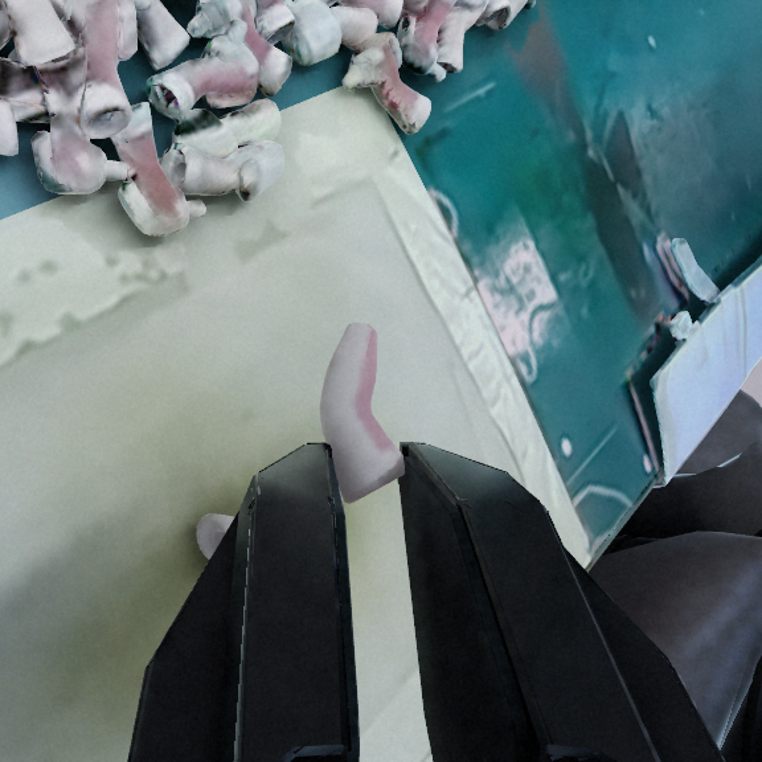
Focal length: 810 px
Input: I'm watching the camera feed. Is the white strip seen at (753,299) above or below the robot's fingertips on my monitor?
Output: above
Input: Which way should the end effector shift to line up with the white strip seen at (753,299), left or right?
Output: right
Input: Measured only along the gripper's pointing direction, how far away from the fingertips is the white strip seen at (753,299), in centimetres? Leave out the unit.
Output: 16.0
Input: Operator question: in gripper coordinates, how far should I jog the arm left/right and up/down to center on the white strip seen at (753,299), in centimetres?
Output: 14.1 to the right, 4.5 down
